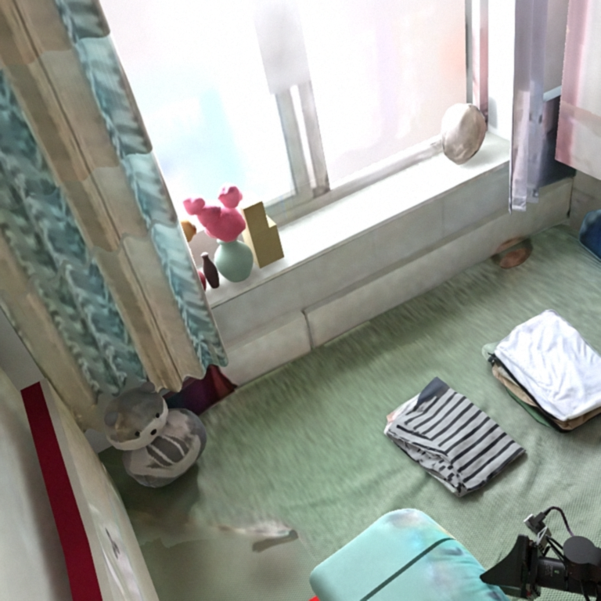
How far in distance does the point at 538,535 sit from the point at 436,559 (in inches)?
8.20

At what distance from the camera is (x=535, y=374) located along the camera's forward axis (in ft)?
6.322

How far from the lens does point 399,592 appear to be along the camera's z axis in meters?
1.282

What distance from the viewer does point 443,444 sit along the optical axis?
188.2 centimetres

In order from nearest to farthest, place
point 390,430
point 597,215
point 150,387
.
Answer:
point 150,387
point 390,430
point 597,215

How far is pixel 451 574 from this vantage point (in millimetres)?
1283

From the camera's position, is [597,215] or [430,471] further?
[597,215]

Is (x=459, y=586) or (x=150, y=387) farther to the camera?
(x=150, y=387)

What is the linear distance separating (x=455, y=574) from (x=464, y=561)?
0.036 meters

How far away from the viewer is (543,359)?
1954mm

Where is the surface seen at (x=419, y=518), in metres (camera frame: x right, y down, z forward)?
(0.262, 0.482, 1.419)

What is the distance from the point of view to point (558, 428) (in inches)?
74.27

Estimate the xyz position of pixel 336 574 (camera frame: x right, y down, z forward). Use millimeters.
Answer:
(77, 581, 1360)

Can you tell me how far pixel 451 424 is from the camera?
1.942 metres

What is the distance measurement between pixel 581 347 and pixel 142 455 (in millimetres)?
1365

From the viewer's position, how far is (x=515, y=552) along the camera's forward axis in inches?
49.09

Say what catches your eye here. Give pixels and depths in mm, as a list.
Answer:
- grey plush toy (178,443): 1876 mm
- grey striped shirt (429,435): 1923 mm

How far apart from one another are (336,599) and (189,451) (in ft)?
2.393
